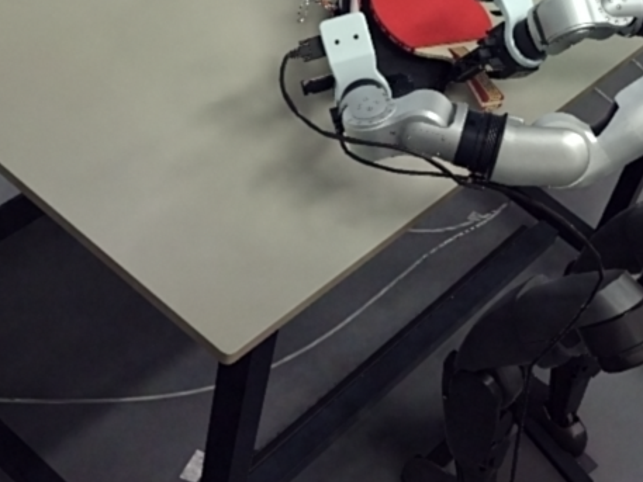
**What is the depth value of point x=220, y=401, in m? Just the number.**
1.30

**please estimate depth for point x=6, y=13
(in m) Just the number.**
1.44

**quick q: point x=418, y=446 farther from cam than point x=131, y=203?**
yes

**which is deeper point x=484, y=271 or point x=612, y=283**
point x=484, y=271

